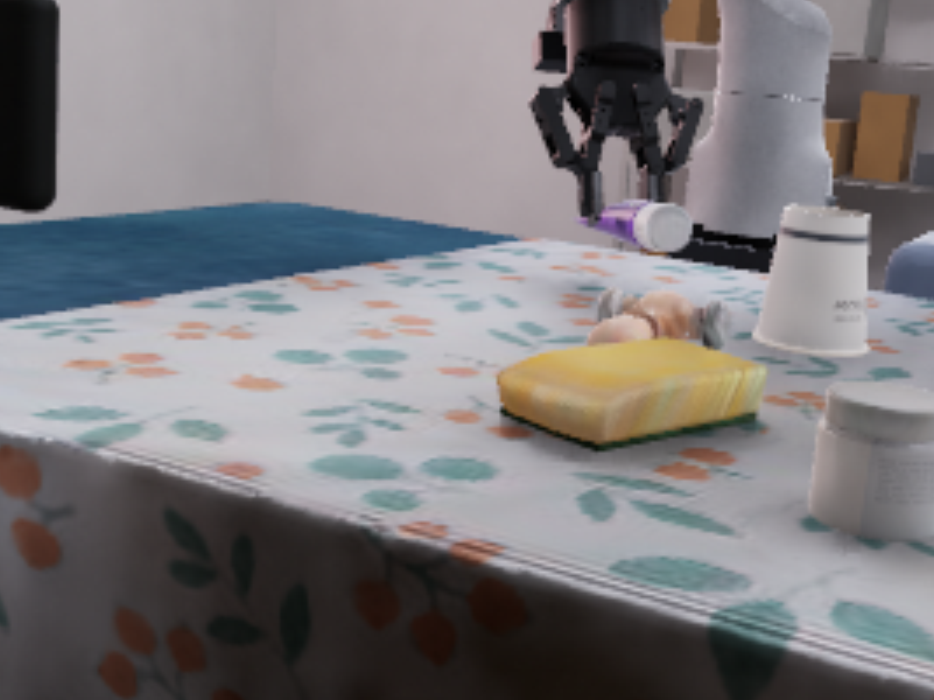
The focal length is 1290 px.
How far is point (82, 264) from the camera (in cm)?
89.5
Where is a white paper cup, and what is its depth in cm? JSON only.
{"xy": [827, 320], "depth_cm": 79.2}
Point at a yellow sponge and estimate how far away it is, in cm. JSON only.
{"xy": [582, 397], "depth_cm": 55.4}
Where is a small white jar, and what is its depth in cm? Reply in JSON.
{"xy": [862, 467], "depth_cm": 47.2}
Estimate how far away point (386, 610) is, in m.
0.446
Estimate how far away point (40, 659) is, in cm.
53.7
